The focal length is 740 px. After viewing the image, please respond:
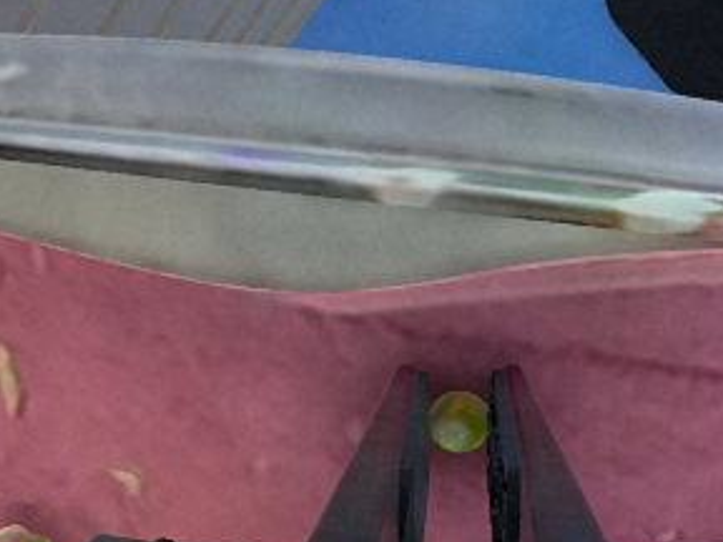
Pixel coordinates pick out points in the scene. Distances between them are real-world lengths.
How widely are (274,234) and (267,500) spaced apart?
0.06 metres

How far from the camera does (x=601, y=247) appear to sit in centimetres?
14.4

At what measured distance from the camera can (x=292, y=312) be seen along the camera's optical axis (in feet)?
0.49

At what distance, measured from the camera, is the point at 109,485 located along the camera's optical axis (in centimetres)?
16.4

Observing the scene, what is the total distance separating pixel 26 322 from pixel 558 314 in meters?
0.12

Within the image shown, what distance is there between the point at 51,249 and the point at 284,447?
6.7 cm

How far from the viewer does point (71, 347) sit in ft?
0.53

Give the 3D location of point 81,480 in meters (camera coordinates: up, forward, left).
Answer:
(-0.050, 0.165, 0.068)

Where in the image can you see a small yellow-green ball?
(468,415)

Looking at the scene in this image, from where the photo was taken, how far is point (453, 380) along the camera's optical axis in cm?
14.7

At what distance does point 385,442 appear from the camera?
10.6cm

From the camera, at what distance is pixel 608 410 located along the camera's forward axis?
14.4 centimetres

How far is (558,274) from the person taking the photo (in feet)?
0.46

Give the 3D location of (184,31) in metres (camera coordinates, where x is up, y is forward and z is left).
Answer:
(0.213, 0.634, 0.164)
